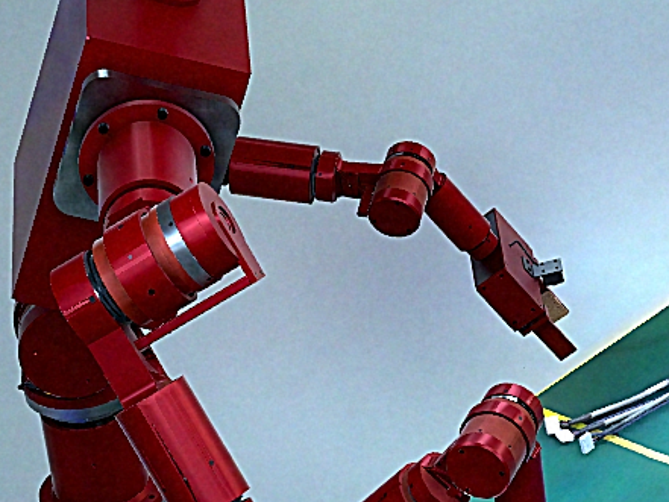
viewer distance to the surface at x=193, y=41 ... 12.6 ft
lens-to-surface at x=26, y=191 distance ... 13.1 ft
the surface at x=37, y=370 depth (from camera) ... 13.3 ft
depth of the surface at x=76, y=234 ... 12.8 ft
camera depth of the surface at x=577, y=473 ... 13.4 ft
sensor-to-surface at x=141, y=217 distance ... 11.9 ft
